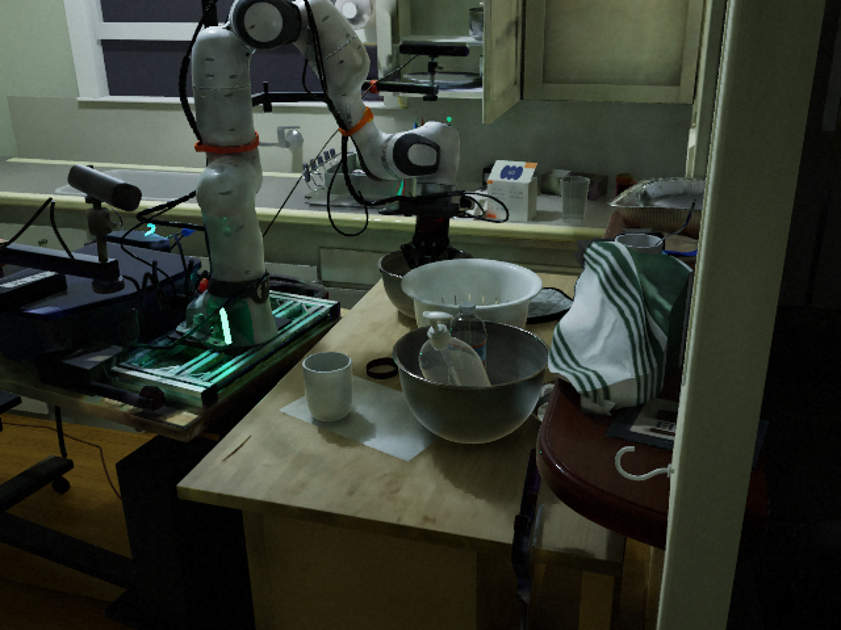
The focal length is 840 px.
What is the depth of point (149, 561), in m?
2.00
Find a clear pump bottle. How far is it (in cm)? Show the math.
Location: (459, 357)
Edges: (419, 361), (482, 361)
Apparent size = 482 - 419 = 63 px
Actual size: about 9.4 cm
Depth = focal length * actual size / apparent size = 840 * 9.4 / 63 = 125.3 cm
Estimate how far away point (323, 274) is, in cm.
271.4
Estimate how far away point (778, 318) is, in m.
2.52
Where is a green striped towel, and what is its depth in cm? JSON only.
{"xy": [613, 316], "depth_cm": 118.3}
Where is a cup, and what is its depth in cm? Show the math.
Location: (323, 378)
Edges: (326, 351), (330, 421)
Apparent size = sqrt((330 - 326)^2 + (421 - 351)^2) = 70 px
Actual size: about 12.1 cm
Depth = focal length * actual size / apparent size = 840 * 12.1 / 70 = 145.2 cm
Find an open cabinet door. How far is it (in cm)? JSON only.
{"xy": [500, 30], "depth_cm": 224.2}
